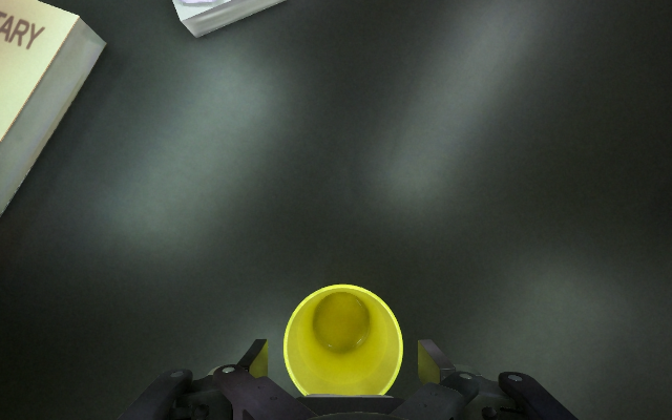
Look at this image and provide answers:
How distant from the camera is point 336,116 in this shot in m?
0.314

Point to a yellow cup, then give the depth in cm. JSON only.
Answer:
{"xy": [353, 356], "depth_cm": 26.1}

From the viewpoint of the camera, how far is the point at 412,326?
0.282 m

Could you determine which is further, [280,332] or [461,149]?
[461,149]

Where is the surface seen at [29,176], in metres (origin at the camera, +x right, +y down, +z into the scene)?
(-0.301, -0.033, 0.305)

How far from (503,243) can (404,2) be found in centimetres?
27.2

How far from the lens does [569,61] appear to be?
1.059 feet

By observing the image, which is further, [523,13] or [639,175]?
[523,13]

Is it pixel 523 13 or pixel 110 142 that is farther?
pixel 523 13

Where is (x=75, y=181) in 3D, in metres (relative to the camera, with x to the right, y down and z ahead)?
(-0.256, -0.028, 0.304)

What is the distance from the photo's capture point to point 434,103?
1.036 ft

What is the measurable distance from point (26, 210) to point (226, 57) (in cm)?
24.6

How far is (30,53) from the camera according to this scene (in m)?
0.279

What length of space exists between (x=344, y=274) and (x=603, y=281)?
0.240 meters

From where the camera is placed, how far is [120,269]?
0.290m

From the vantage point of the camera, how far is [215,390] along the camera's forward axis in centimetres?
12.4

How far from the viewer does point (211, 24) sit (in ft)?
1.058

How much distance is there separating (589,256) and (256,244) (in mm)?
314
